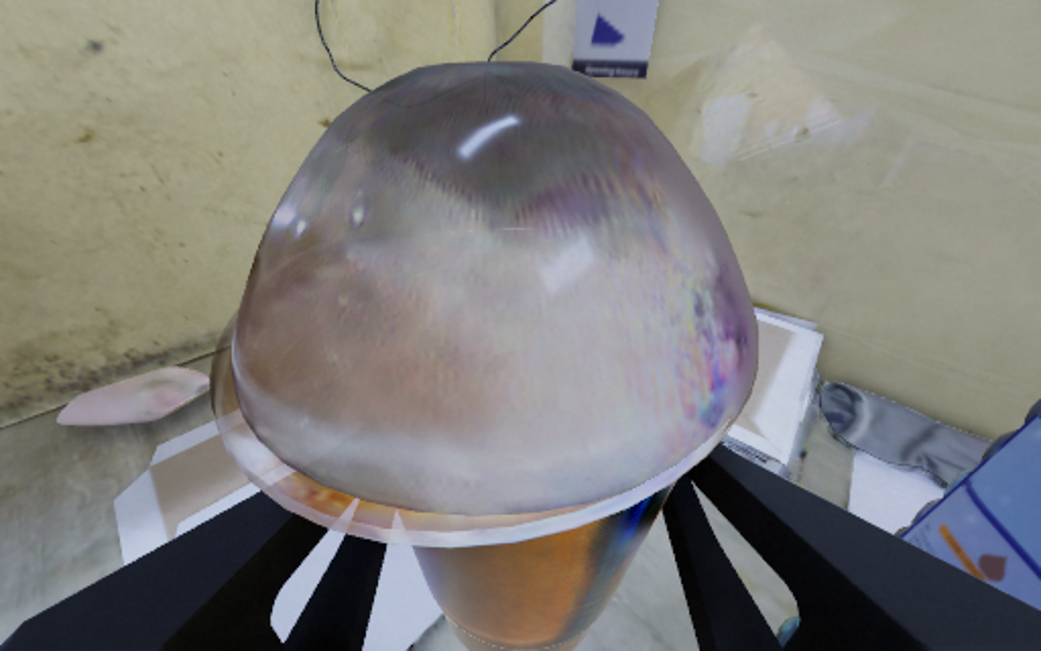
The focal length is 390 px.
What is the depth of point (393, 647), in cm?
21.8
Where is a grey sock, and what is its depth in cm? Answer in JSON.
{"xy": [861, 426], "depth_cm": 35.7}
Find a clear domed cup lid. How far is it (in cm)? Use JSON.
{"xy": [491, 293], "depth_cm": 3.6}
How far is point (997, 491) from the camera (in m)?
0.108
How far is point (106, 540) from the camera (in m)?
0.269
